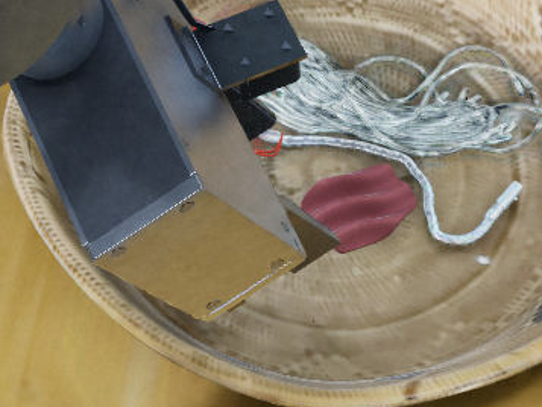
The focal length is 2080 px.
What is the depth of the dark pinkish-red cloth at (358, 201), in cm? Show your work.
Physical span ~ 3.6 cm
Edge pixels: (338, 176), (387, 236)
Span in the image = sqrt((387 - 338)**2 + (236 - 176)**2) = 77 px
Depth = focal length * physical span / span in the image = 2080 * 3.6 / 77 = 97.2 cm
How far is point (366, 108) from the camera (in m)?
0.990
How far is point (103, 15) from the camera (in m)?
0.682
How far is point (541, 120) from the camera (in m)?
0.991
